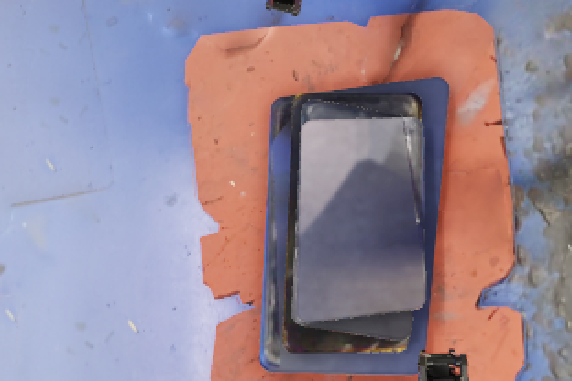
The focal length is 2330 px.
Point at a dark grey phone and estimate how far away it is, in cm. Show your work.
Pixel: (352, 167)
Opposite edges: (361, 119), (361, 316)
Span in the image = 316 − 119 = 197 px
Physical span ≈ 12.1 cm
Depth = focal length × physical span / span in the image = 2330 × 12.1 / 197 = 143.1 cm
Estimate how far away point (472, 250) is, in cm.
145.4
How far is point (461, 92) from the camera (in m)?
1.48
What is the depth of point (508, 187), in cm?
146.2
